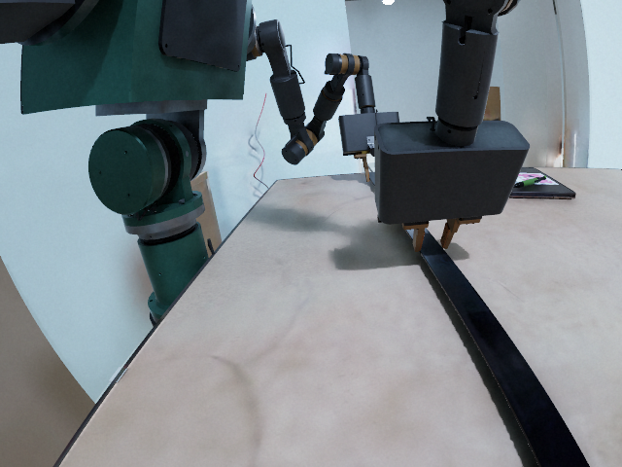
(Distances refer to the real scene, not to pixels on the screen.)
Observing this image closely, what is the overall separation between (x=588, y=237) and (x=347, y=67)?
1.995ft

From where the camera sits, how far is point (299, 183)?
84.2 cm

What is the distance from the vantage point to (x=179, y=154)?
39.1 centimetres

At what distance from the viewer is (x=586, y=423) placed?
132 mm

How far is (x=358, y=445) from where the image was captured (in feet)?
0.553

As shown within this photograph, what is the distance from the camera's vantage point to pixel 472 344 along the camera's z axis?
23.3 cm

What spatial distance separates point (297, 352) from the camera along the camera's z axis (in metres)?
0.257

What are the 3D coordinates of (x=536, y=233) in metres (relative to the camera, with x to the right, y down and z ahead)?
(0.340, -0.001, 0.405)

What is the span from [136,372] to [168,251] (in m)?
0.200

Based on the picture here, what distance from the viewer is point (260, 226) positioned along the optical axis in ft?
1.842

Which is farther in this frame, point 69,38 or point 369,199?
point 369,199

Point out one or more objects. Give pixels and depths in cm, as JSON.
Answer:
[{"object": "long black ruler", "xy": [527, 404], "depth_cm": 15.3}]

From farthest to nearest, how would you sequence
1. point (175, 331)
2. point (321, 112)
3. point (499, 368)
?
point (321, 112) > point (175, 331) > point (499, 368)

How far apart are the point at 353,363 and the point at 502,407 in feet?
0.392

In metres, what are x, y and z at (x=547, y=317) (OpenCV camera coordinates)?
(0.222, 0.079, 0.240)

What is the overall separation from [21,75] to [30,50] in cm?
3.0

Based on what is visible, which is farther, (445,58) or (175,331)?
(175,331)

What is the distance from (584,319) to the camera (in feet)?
0.728
